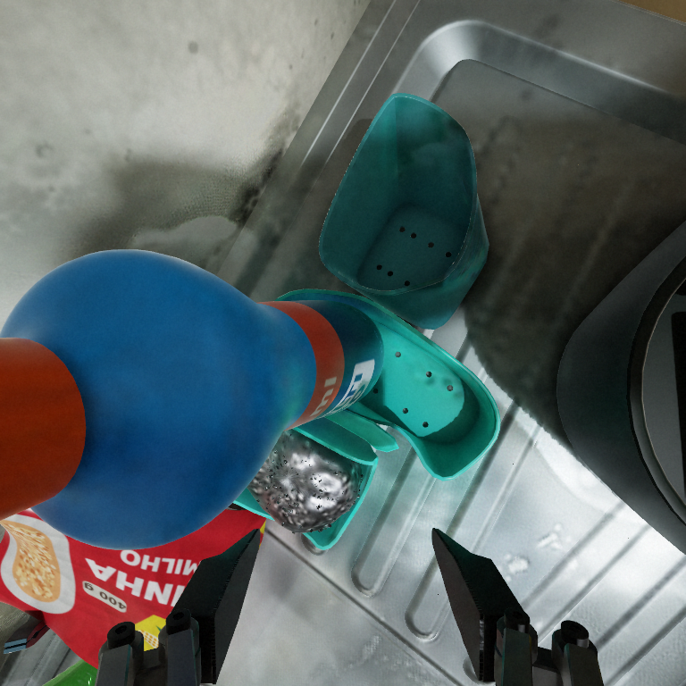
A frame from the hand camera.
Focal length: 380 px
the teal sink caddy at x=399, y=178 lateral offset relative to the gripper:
right: 37 mm
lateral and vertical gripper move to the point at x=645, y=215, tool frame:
right: 194 mm and up: 162 mm
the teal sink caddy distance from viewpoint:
257 mm
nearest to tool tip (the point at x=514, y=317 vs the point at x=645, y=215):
the point at x=514, y=317
